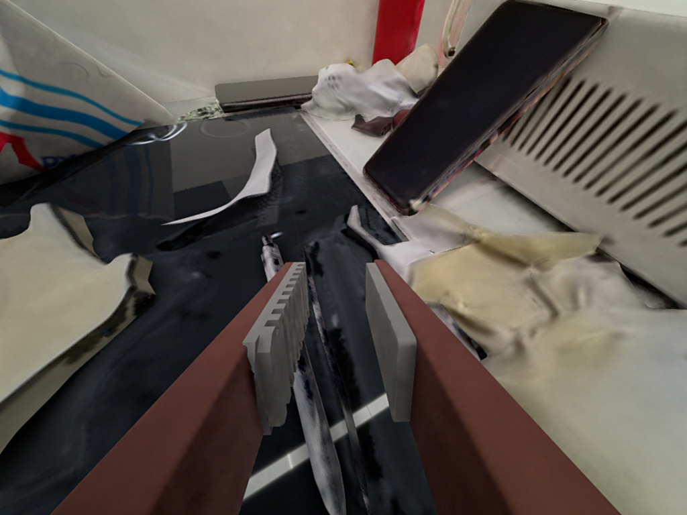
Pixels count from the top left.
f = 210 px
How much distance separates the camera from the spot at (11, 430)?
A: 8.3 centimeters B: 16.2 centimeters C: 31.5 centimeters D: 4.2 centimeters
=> A: 8.3 centimeters
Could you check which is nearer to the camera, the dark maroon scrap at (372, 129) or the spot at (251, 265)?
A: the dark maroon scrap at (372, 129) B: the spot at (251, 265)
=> B: the spot at (251, 265)
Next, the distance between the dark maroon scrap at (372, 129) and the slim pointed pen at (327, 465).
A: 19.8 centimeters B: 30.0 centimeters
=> B: 30.0 centimeters
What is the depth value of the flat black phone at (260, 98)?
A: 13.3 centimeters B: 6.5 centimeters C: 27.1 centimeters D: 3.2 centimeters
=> C: 27.1 centimeters
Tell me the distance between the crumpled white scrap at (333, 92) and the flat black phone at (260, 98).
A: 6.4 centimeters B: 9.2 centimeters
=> B: 9.2 centimeters
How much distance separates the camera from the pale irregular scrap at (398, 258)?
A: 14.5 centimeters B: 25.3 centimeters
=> A: 14.5 centimeters
